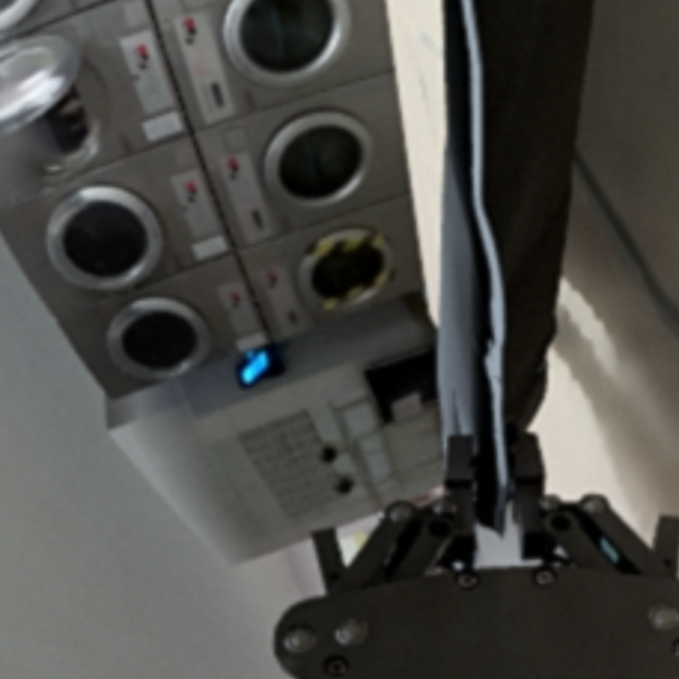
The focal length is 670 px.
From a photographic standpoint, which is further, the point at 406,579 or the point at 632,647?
the point at 406,579

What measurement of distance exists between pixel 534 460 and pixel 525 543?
2.3 cm

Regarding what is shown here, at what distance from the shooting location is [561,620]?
0.380 feet

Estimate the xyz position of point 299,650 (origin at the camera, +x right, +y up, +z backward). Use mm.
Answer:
(-9, -60, -119)

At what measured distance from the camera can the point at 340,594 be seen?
13.0 centimetres

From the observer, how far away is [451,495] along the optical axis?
159 millimetres

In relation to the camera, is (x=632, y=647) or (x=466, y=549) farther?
(x=466, y=549)

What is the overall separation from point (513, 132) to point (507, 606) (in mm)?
174

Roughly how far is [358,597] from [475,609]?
2.3cm

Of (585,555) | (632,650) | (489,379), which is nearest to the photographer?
(632,650)

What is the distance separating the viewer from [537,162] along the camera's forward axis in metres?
0.277

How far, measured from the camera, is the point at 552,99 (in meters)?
0.261

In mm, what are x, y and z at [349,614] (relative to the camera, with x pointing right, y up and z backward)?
(0, -54, -125)

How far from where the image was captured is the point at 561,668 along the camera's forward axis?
0.351 feet

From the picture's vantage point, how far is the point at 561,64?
25.2 centimetres

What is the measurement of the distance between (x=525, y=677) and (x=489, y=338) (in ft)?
0.251

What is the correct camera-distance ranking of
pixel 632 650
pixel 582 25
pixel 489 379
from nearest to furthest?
pixel 632 650
pixel 489 379
pixel 582 25

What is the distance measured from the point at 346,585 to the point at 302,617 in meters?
0.014

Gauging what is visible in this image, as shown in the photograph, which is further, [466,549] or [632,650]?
[466,549]

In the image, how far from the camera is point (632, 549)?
131 mm

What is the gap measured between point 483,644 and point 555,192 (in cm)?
27.4

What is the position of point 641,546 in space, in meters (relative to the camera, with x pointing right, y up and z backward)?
(0.064, -0.047, -0.131)

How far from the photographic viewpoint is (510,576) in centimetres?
12.7
